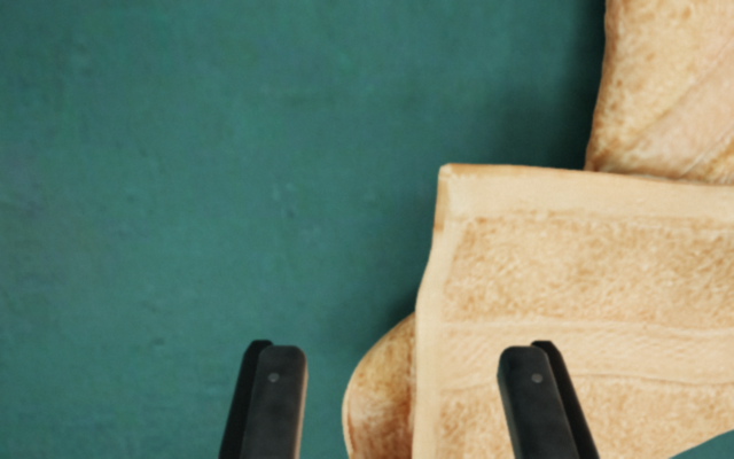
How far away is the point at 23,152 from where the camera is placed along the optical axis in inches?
10.03

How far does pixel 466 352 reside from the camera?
231 millimetres

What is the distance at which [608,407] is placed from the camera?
25.4 centimetres

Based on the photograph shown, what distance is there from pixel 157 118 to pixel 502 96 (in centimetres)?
13.1

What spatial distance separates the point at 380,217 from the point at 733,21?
0.466 ft

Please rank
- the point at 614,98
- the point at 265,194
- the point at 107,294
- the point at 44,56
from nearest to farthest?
1. the point at 614,98
2. the point at 44,56
3. the point at 265,194
4. the point at 107,294

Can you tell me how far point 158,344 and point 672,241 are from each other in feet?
0.744

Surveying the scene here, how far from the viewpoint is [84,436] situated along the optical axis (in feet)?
1.130

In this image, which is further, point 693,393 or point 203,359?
point 203,359

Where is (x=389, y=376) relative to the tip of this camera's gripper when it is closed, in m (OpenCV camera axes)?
(0.006, 0.034, 0.121)

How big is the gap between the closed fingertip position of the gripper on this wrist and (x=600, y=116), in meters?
0.126

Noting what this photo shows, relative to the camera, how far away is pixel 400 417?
279mm

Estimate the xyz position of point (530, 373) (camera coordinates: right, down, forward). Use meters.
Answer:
(0.033, 0.029, 0.131)

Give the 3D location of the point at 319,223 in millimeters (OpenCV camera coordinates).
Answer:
(-20, -3, 274)

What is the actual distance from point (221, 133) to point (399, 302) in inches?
4.32

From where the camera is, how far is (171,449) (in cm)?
35.1

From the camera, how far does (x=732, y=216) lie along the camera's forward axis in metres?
0.222

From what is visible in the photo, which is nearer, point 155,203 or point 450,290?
point 450,290

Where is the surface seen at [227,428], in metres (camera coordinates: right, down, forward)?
(-0.026, 0.037, 0.123)

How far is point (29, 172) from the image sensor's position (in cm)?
26.0

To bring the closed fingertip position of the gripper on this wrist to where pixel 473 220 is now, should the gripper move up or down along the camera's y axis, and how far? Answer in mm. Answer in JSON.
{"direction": "up", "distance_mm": 28}

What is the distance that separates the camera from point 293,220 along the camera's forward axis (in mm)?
273

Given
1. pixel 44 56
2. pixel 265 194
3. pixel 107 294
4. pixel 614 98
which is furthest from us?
pixel 107 294

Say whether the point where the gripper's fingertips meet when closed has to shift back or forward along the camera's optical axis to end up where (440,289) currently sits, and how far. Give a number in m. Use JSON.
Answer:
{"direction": "forward", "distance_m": 0.076}

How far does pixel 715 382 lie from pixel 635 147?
0.106 metres

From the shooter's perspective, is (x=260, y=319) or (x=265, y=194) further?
(x=260, y=319)

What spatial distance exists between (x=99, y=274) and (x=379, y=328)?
0.128 meters
